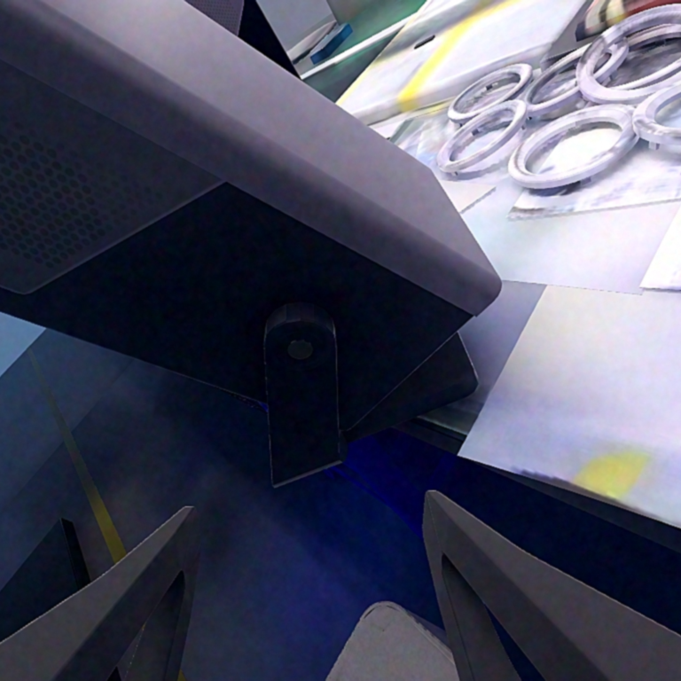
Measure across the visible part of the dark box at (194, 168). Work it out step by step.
Actual span ≈ 16.5 cm
Opposite edges: (95, 344), (260, 52)
Span in the image = √((260 − 95)² + (344 − 52)²) = 335 px
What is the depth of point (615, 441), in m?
0.188
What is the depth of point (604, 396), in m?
0.203
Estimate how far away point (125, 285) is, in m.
0.173
